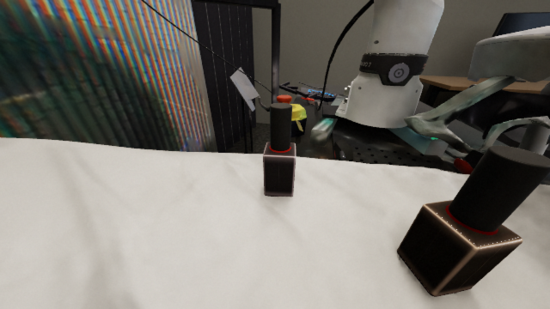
What's the range from the camera to the nail polish bottle @ (452,255)? Approx. 83 millimetres
Find the depth of the spot at pixel (362,172). Approx. 182 millimetres
Where along the depth axis is the spot at pixel (14,220), counting from the camera? Approx. 138 millimetres
Straight-line distance, the spot at pixel (357,185) to the spot at pixel (362,172)? Approx. 21 millimetres
Check whether the spot at pixel (392,27) lies at a greater depth than the spot at pixel (357,185). Reply YES or NO. YES
I want to know how far the spot at pixel (181,289) is from the camera. Approx. 98 millimetres
